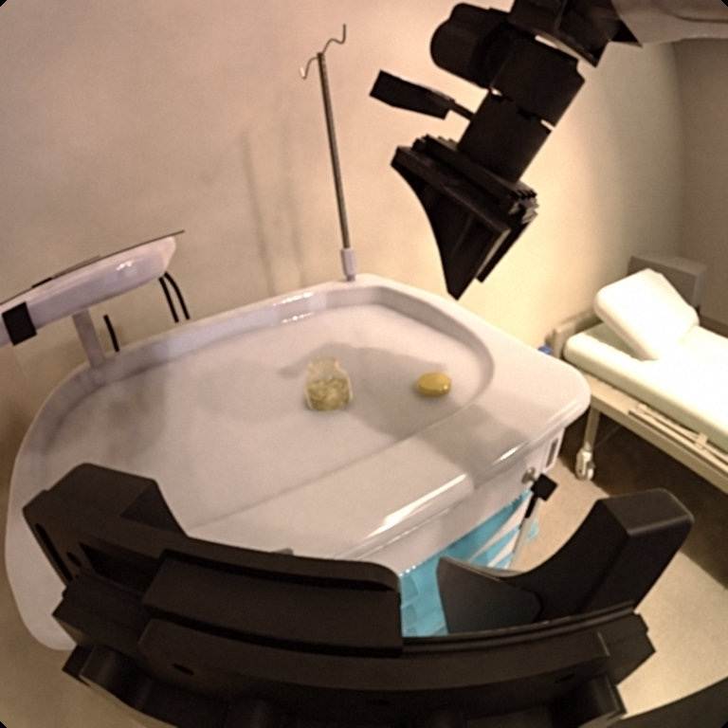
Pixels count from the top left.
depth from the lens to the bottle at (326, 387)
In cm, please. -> 34.2 centimeters
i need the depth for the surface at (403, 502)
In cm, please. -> 22.7 centimeters
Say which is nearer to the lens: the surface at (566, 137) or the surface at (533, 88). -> the surface at (533, 88)
